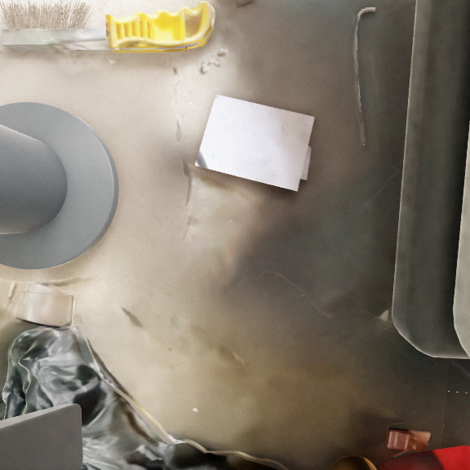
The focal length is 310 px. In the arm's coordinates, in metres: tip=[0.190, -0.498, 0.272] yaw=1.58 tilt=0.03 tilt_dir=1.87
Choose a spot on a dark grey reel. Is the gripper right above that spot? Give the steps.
Dark grey reel: at (19, 221)
Going straight down, the gripper lands at: (273, 264)
Gap right in the image: about -0.204 m
Gap up in the image: about 0.044 m
Image right, in the arm's axes = (cos(yaw), sin(yaw)) = (cos(1.58), sin(1.58)) = (-0.009, 1.000)
Image up, in the arm's axes = (-sin(yaw), cos(yaw)) = (-1.000, -0.009)
Move = gap right * image right + gap up * image up = -0.204 * (-0.009, 1.000) + 0.044 * (-1.000, -0.009) = (-0.042, -0.204) m
Goal = tip + move = (0.190, -0.498) + (-0.042, -0.204) = (0.148, -0.702) m
Distance to move = sqrt((-0.042)^2 + (-0.204)^2) = 0.208 m
Lined up (within 0.02 m)? 0.208 >= 0.02, so no
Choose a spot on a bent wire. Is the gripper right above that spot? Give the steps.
Bent wire: at (357, 87)
Going straight down, the gripper lands at: (273, 264)
Gap right in the image: about 0.083 m
Gap up in the image: about 0.178 m
Image right, in the arm's axes = (cos(yaw), sin(yaw)) = (cos(1.58), sin(1.58)) = (-0.009, 1.000)
Image up, in the arm's axes = (-sin(yaw), cos(yaw)) = (-1.000, -0.009)
Move = gap right * image right + gap up * image up = 0.083 * (-0.009, 1.000) + 0.178 * (-1.000, -0.009) = (-0.179, 0.081) m
Goal = tip + move = (0.190, -0.498) + (-0.179, 0.081) = (0.011, -0.417) m
Distance to move = sqrt((-0.179)^2 + 0.081^2) = 0.196 m
Lined up (within 0.02 m)? 0.196 >= 0.02, so no
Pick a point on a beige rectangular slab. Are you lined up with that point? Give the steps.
Beige rectangular slab: at (59, 308)
Going straight down, the gripper lands at: (273, 264)
Gap right in the image: about -0.214 m
Gap up in the image: about -0.043 m
Image right, in the arm's axes = (cos(yaw), sin(yaw)) = (cos(1.58), sin(1.58)) = (-0.009, 1.000)
Image up, in the arm's axes = (-sin(yaw), cos(yaw)) = (-1.000, -0.009)
Move = gap right * image right + gap up * image up = -0.214 * (-0.009, 1.000) + (-0.043) * (-1.000, -0.009) = (0.045, -0.214) m
Goal = tip + move = (0.190, -0.498) + (0.045, -0.214) = (0.235, -0.712) m
Distance to move = sqrt(0.045^2 + (-0.214)^2) = 0.219 m
Lined up (within 0.02 m)? 0.219 >= 0.02, so no
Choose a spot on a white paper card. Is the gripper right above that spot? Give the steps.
White paper card: at (253, 148)
Going straight down, the gripper lands at: (273, 264)
Gap right in the image: about -0.021 m
Gap up in the image: about 0.116 m
Image right, in the arm's axes = (cos(yaw), sin(yaw)) = (cos(1.58), sin(1.58)) = (-0.009, 1.000)
Image up, in the arm's axes = (-sin(yaw), cos(yaw)) = (-1.000, -0.009)
Move = gap right * image right + gap up * image up = -0.021 * (-0.009, 1.000) + 0.116 * (-1.000, -0.009) = (-0.116, -0.022) m
Goal = tip + move = (0.190, -0.498) + (-0.116, -0.022) = (0.074, -0.520) m
Distance to move = sqrt((-0.116)^2 + (-0.022)^2) = 0.118 m
Lined up (within 0.02 m)? 0.118 >= 0.02, so no
